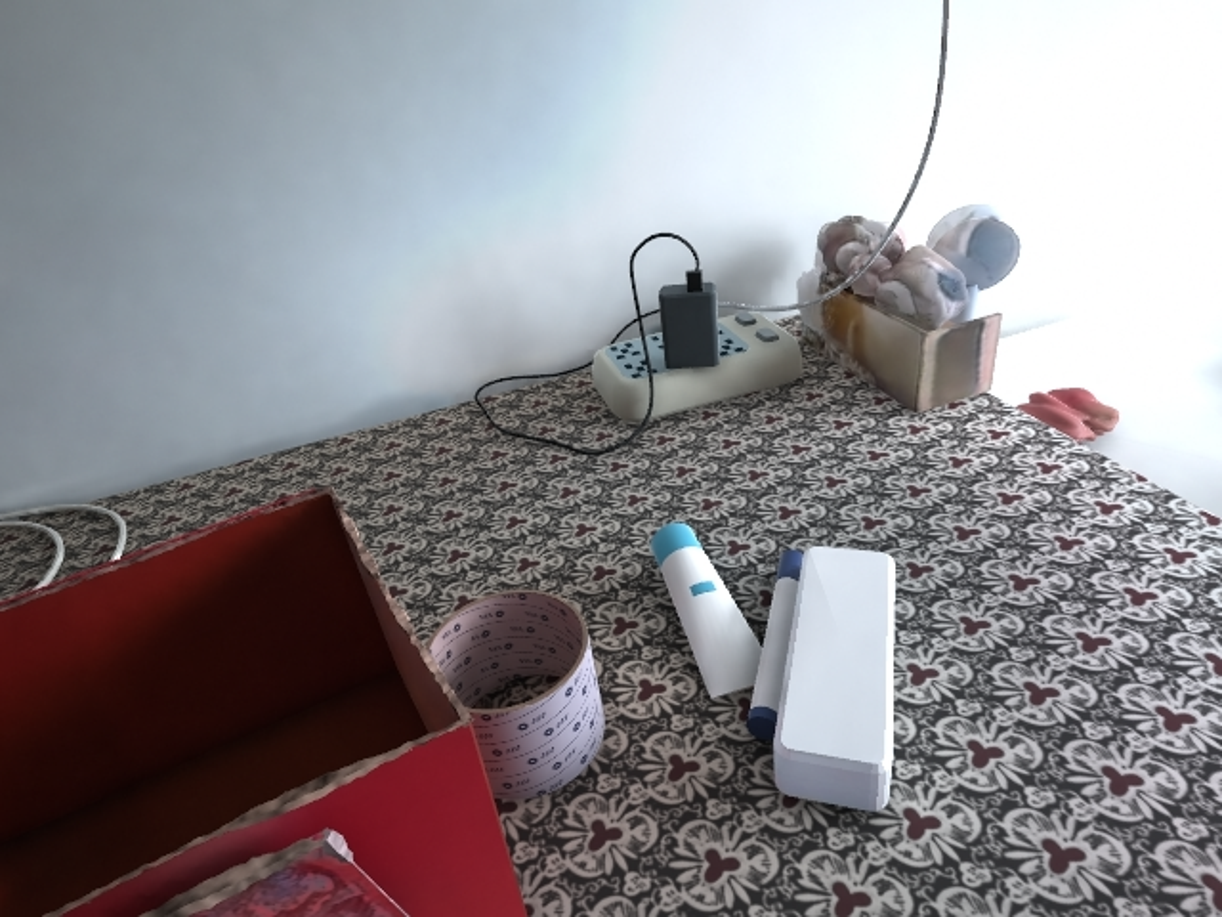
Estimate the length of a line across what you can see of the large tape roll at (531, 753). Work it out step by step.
Actual size ~ 9.5 cm
Edge pixels: (488, 596), (571, 779)
Size in the image = sqrt((571 - 488)**2 + (779 - 596)**2) = 201 px
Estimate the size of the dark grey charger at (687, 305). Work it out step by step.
Actual size ~ 7.6 cm
Edge pixels: (685, 273), (693, 366)
Size in the image = sqrt((693 - 685)**2 + (366 - 273)**2) = 93 px
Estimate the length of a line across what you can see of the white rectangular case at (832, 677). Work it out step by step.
Actual size ~ 4.8 cm
Edge pixels: (784, 675), (893, 681)
Size in the image = sqrt((893 - 784)**2 + (681 - 675)**2) = 109 px
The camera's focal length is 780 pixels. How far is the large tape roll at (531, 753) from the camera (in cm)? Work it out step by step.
Distance from the camera = focal length * actual size / size in the image = 780 * 9.5 / 201 = 36.9 cm
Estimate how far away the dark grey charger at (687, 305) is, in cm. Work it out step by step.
Distance from the camera = focal length * actual size / size in the image = 780 * 7.6 / 93 = 63.7 cm
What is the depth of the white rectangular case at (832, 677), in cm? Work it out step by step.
Distance from the camera = focal length * actual size / size in the image = 780 * 4.8 / 109 = 34.3 cm
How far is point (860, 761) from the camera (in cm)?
31.8
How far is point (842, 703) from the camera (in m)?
0.34
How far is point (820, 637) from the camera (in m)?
0.38
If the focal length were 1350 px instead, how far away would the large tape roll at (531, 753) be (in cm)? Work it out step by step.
Distance from the camera = focal length * actual size / size in the image = 1350 * 9.5 / 201 = 63.8 cm
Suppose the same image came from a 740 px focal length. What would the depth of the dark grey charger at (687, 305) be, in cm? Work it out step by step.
Distance from the camera = focal length * actual size / size in the image = 740 * 7.6 / 93 = 60.5 cm
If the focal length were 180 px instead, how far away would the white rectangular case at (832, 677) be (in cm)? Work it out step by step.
Distance from the camera = focal length * actual size / size in the image = 180 * 4.8 / 109 = 7.9 cm
